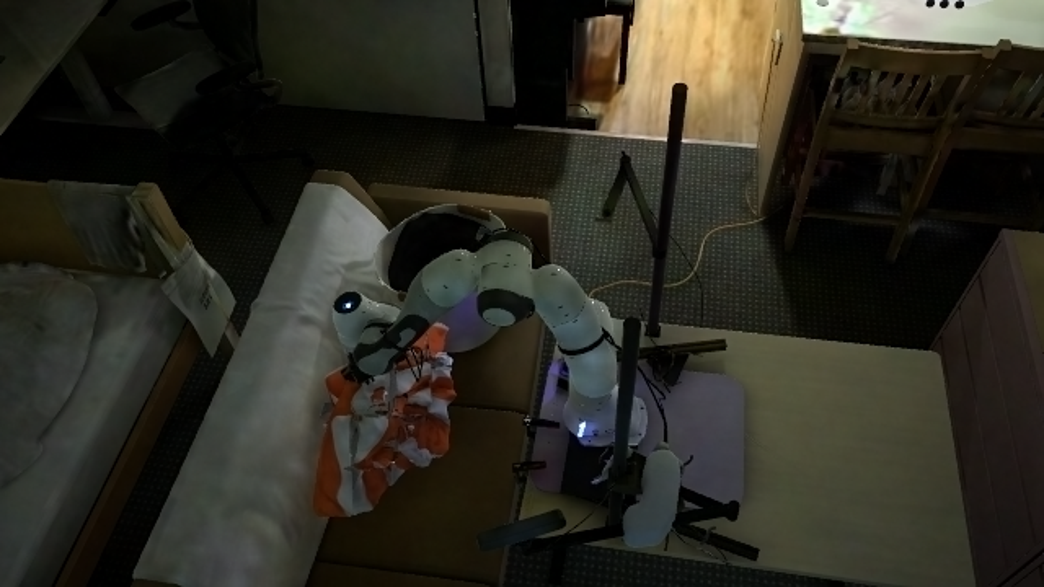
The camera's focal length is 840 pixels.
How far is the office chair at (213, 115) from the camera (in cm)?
335.4
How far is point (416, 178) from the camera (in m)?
3.93
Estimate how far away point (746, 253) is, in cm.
357.3
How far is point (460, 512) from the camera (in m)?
2.46
